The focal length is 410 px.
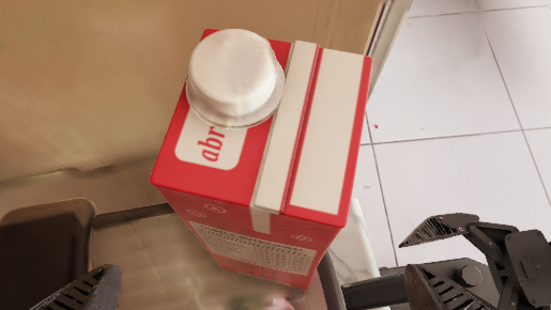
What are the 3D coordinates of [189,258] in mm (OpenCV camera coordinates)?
(-68, 82, 324)

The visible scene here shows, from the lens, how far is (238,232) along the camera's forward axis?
0.18 metres

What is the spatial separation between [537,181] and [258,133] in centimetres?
168.7

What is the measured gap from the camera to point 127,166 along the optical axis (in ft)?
1.31

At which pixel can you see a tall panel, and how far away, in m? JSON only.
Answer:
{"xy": [402, 8], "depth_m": 0.269}

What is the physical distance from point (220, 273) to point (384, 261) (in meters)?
1.19

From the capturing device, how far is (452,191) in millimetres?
1504

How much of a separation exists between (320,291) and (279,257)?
0.12 meters

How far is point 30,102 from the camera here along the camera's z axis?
271 mm

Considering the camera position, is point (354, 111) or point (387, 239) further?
point (387, 239)

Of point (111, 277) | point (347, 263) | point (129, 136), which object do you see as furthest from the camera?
point (347, 263)

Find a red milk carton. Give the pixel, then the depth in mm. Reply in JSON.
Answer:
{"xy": [276, 205], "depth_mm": 133}

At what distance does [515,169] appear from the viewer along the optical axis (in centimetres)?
154.3

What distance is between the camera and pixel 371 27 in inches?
11.12

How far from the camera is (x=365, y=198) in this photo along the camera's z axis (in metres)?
1.49

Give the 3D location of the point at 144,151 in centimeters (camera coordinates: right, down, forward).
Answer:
(-12.2, -0.4, 37.7)

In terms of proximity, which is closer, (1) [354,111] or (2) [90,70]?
(1) [354,111]

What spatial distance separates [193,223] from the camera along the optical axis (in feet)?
0.61

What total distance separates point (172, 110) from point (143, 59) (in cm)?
7.0
